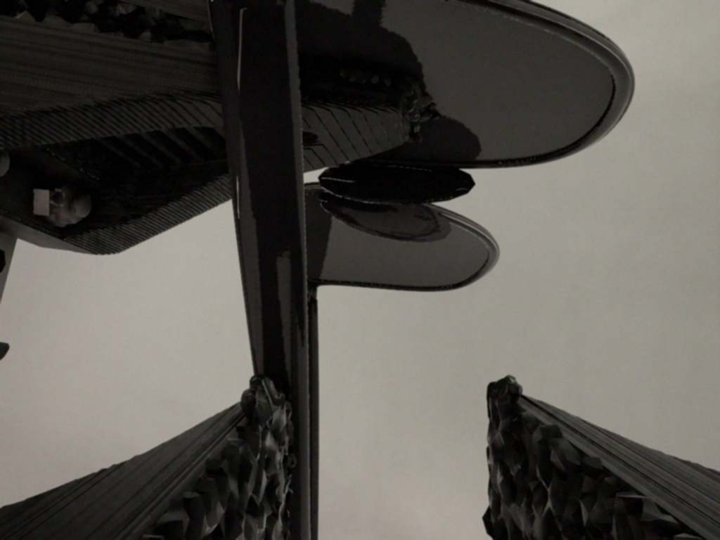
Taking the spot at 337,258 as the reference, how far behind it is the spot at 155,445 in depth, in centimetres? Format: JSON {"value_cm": 26.1}
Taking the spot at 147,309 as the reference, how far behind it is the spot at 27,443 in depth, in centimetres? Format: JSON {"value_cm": 8.9}
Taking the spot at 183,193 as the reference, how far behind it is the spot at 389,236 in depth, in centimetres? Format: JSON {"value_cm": 2.2}
